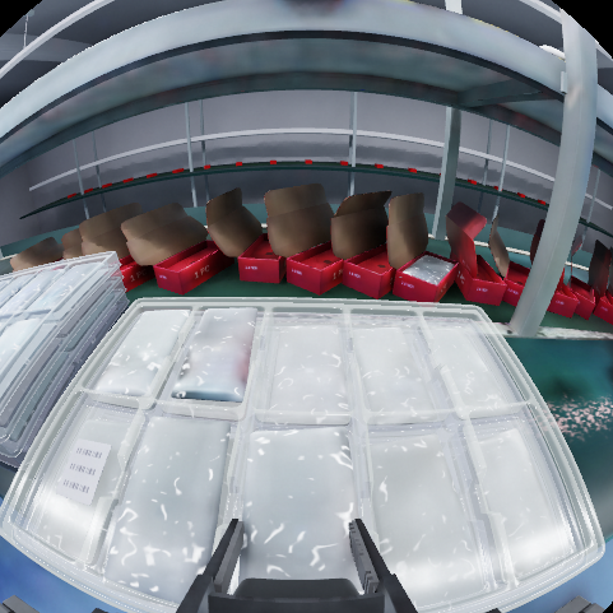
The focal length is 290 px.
1. What is the distance between the camera and point (427,43), in mm?
I'd estimate 209 mm.
2. If I drew a straight line from point (315,526) to point (254,468), how long would it be, in mm?
About 52 mm, straight-line.
3. What's the distance to point (315,526) from the camera position, in mm?
Close to 118 mm.
4. how far behind point (254,468), depth-wise, is the grey slanting strut located at (569,208), in mm?
I'd say 98 mm.
5. What is the Euclidean distance between the red box located at (403,247) and the grey slanting strut located at (569,208), in mm?
About 268 mm, straight-line.
